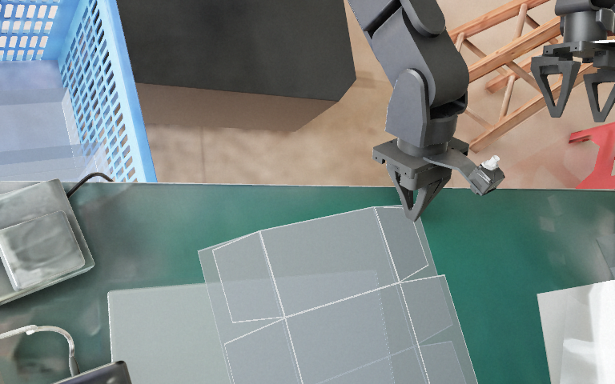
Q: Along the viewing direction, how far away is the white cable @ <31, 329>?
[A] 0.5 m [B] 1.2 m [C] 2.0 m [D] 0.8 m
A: A
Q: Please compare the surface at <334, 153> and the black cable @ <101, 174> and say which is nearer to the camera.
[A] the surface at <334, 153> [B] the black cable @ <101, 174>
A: B
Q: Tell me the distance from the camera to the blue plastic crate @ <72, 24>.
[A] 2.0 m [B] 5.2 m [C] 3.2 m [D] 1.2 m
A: D
